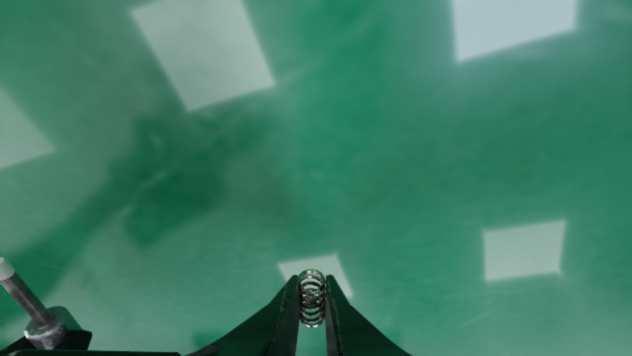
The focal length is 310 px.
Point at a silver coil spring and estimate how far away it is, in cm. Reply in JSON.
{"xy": [312, 292], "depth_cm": 12.8}
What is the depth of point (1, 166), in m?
0.181
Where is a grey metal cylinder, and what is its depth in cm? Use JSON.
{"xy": [54, 330], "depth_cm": 17.9}
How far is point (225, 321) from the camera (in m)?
0.255
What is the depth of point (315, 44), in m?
0.128
